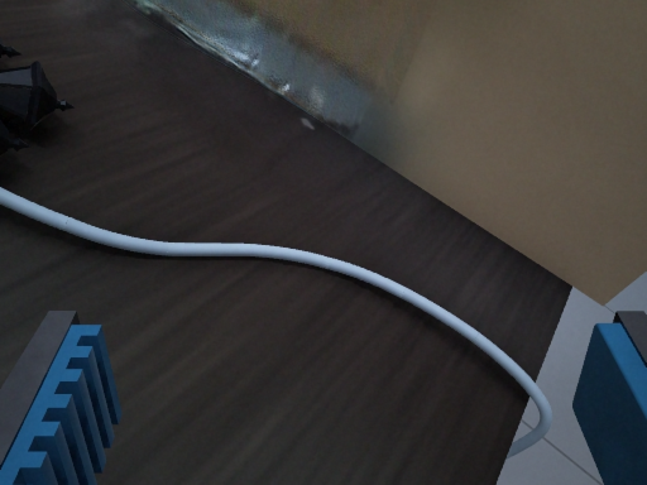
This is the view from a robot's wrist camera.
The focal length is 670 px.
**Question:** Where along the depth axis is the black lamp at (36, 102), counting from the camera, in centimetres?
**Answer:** Around 24.6 centimetres.

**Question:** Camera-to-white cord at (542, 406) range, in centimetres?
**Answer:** Around 27.7 centimetres.

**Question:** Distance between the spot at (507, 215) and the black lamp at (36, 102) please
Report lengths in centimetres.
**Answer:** Around 23.9 centimetres.

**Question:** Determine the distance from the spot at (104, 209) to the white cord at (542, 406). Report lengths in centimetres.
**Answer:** Around 19.1 centimetres.

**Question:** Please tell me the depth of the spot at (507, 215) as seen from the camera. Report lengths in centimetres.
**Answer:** Around 36.4 centimetres.

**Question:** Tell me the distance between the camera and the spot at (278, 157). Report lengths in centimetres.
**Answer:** Around 33.3 centimetres.

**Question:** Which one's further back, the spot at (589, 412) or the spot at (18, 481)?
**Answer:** The spot at (589, 412).

